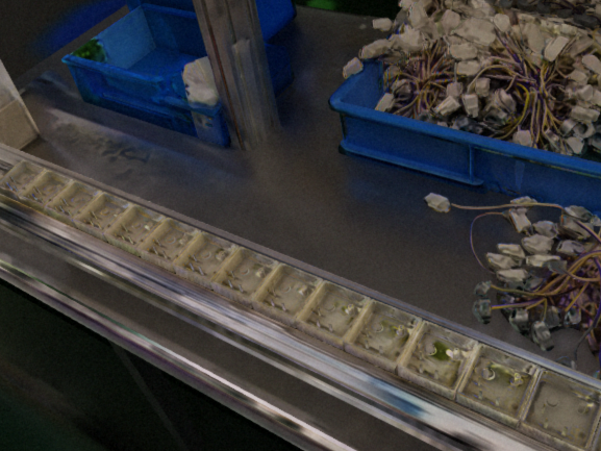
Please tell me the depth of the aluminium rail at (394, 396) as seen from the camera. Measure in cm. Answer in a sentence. The camera sees the aluminium rail at (394, 396) at a depth of 50.3 centimetres.
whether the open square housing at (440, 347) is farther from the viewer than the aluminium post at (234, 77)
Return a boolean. false
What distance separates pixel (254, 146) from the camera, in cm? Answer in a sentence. The z-distance from the camera to pixel (254, 146) is 95.8 centimetres.
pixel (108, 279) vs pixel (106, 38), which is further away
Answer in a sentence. Of pixel (108, 279) and pixel (106, 38), the camera is farther from pixel (106, 38).
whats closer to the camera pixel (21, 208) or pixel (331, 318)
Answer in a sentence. Checking pixel (21, 208) against pixel (331, 318), the one with less depth is pixel (331, 318).
